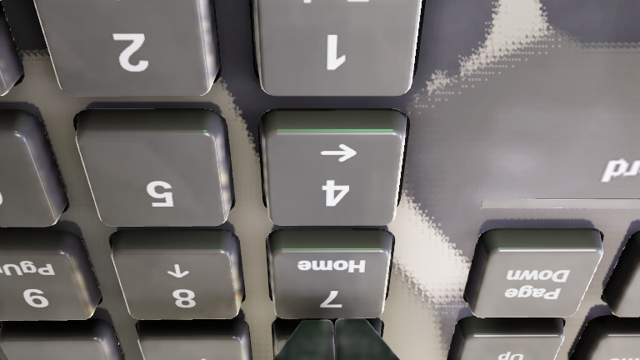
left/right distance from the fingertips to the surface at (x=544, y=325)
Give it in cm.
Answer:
Right: 2.9 centimetres.
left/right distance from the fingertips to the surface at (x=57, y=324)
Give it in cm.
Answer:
Left: 3.8 centimetres.
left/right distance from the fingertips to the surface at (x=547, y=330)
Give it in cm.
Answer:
Right: 3.0 centimetres.
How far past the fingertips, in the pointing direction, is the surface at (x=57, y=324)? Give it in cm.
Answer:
Around 0.6 centimetres.
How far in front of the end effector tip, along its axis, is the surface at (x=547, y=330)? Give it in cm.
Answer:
Around 0.5 centimetres.
